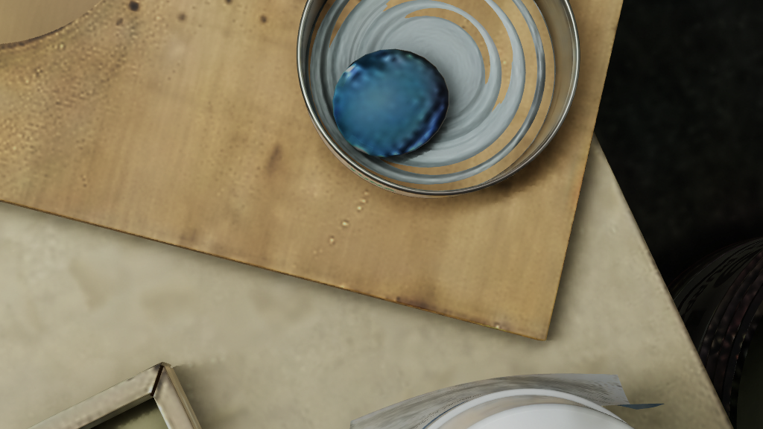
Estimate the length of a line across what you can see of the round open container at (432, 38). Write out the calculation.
Physical span: about 8.7 cm
Endpoints: (304, 99), (572, 99)
Span in the image = 572 - 304 = 268 px
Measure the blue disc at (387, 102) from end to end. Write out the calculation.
Physical span: about 3.7 cm
Endpoints: (335, 120), (446, 83)
Span in the image = sqrt((446 - 335)^2 + (120 - 83)^2) = 117 px
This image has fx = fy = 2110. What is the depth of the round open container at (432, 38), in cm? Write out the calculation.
Depth = focal length * physical span / span in the image = 2110 * 8.7 / 268 = 68.5 cm
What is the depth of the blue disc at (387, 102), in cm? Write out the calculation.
Depth = focal length * physical span / span in the image = 2110 * 3.7 / 117 = 66.7 cm
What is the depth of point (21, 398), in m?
0.690
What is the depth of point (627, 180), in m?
1.616
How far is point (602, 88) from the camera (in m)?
0.685
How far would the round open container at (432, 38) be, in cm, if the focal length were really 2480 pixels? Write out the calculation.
Depth = focal length * physical span / span in the image = 2480 * 8.7 / 268 = 80.5 cm
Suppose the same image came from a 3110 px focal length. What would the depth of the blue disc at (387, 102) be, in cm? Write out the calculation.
Depth = focal length * physical span / span in the image = 3110 * 3.7 / 117 = 98.4 cm
